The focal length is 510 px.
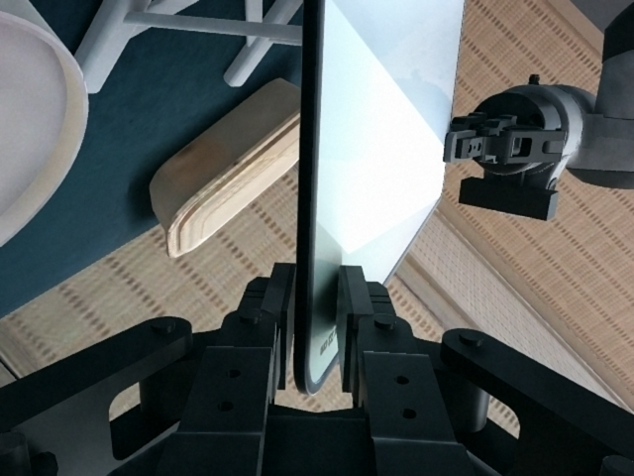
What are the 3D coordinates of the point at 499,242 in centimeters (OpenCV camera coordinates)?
(42.3, 1.0, 118.7)

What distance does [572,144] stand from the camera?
19.66 inches

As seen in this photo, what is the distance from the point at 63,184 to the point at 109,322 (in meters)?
0.39

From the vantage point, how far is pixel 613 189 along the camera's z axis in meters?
1.07

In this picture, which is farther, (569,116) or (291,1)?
(569,116)

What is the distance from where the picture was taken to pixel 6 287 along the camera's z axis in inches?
13.81

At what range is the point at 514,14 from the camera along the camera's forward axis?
3.393 feet

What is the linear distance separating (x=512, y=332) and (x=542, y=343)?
15.9 centimetres

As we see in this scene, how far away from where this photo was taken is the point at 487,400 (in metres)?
0.11

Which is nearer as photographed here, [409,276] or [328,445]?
[328,445]

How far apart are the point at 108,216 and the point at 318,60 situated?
0.32m

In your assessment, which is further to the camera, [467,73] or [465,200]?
[467,73]

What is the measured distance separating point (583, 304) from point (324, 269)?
119.1 centimetres

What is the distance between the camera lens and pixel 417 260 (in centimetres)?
77.1

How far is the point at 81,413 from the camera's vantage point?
8.9 centimetres

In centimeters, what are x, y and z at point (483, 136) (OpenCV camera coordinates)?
(12.8, -7.8, 39.4)

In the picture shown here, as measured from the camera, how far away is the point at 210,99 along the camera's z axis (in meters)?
0.37
